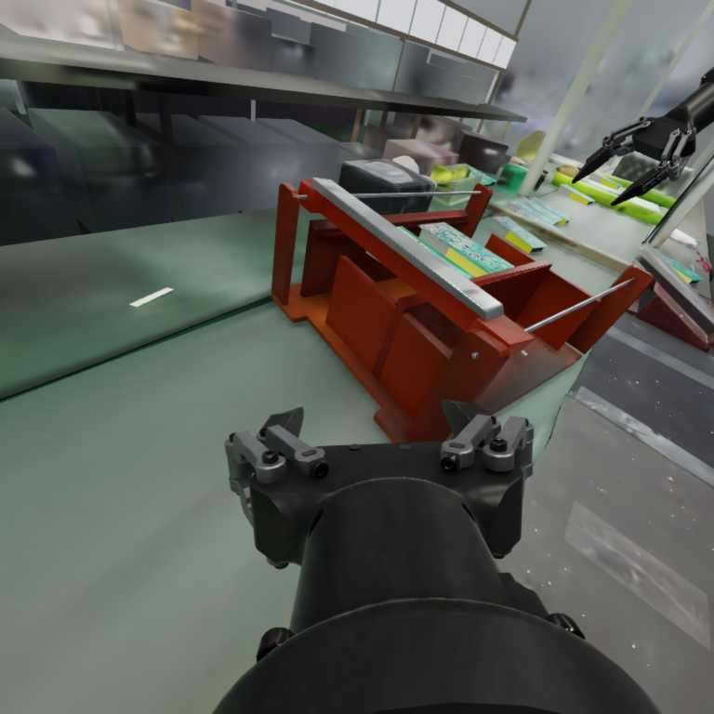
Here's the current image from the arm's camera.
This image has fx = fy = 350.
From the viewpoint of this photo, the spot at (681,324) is 0.746 meters away.
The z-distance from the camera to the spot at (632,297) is 0.533 meters.
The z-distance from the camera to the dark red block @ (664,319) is 0.760 meters.
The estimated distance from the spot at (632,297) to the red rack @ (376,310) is 0.412 meters.
